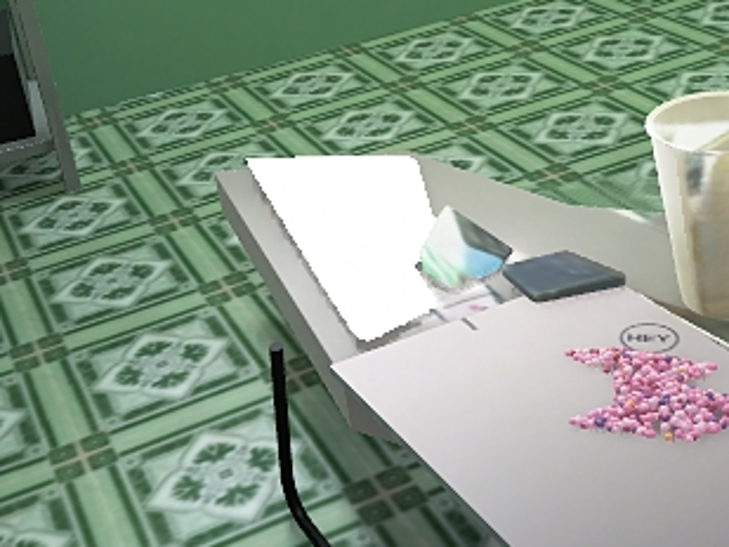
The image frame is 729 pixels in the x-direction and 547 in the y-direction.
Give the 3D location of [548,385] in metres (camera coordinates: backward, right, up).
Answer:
(-1.221, 0.177, -0.108)

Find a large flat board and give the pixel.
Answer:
(687,526)

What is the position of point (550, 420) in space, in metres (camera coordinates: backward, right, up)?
(-1.172, 0.172, -0.136)

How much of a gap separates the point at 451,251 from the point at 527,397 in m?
0.309

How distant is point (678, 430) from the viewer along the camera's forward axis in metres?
1.124

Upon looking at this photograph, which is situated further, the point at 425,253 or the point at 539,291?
the point at 425,253

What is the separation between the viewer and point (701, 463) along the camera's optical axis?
1092mm

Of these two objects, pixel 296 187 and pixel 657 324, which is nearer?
pixel 657 324

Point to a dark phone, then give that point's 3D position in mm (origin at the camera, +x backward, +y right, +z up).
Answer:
(560,272), at (-1383, 215, 2)

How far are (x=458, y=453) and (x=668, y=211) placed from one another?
34.0 centimetres

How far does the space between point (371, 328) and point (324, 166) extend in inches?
17.52

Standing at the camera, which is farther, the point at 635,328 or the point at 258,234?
the point at 258,234

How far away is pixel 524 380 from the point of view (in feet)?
4.046

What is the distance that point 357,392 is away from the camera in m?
1.255

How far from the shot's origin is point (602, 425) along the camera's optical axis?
3.775ft

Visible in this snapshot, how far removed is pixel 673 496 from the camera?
1.060 metres

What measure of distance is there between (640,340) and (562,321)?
8.7cm

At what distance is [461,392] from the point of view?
1.231m

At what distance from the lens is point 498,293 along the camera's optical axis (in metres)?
1.410
